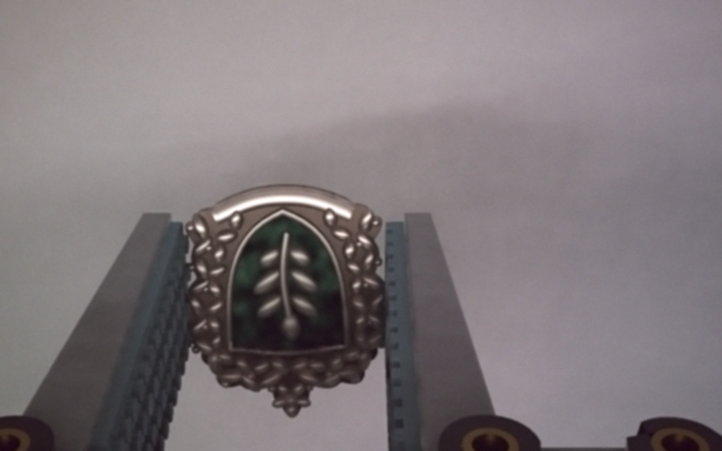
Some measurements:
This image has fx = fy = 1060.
farther object (the surface at (228, 328) | the surface at (696, 366))	surface at (696, 366)
front-most of the surface at (397, 279), the surface at (426, 174)	surface at (397, 279)
distance camera to the surface at (23, 433) (centimetres)	11
camera depth of the surface at (436, 309) (centimetres)	15
lens-to-surface at (430, 197) distance (centimetres)	26
true distance the surface at (430, 197) to the surface at (228, 328) (centimetres)	10
distance from the surface at (436, 309) to the surface at (397, 279) (centimetres)	1
